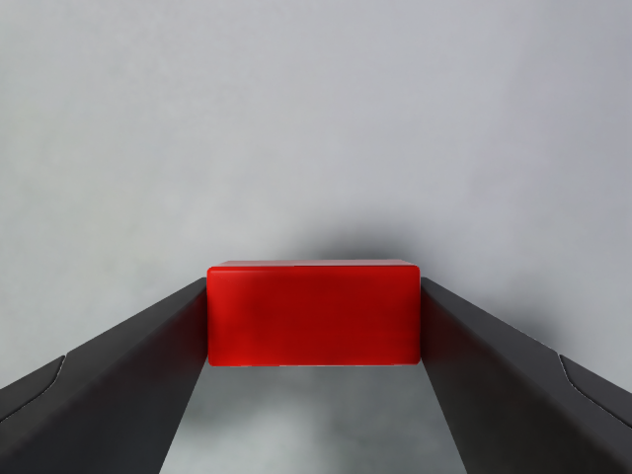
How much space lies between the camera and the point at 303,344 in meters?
0.07

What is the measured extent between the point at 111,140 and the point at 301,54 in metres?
0.10

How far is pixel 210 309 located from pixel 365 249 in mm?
76

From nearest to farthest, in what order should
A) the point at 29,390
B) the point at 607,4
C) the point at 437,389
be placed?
1. the point at 29,390
2. the point at 437,389
3. the point at 607,4

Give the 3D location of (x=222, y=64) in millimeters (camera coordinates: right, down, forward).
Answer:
(-43, -80, 120)

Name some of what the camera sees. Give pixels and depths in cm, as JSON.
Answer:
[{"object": "red block", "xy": [333, 308], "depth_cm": 6.6}]

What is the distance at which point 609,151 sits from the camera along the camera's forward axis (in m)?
0.12

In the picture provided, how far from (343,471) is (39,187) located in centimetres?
19.8

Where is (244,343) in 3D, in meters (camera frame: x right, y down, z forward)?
(-0.018, 0.027, 0.067)

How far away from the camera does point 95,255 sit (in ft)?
0.40

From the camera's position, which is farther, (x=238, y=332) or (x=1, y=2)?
(x=1, y=2)

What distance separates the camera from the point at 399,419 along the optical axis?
12.4cm

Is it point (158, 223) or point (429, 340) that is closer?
point (429, 340)

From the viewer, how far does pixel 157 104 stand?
121 mm

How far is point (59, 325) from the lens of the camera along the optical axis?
0.406 feet

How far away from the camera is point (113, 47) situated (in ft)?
0.40

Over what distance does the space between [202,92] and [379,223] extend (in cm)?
10.3

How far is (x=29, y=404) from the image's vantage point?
3.3cm
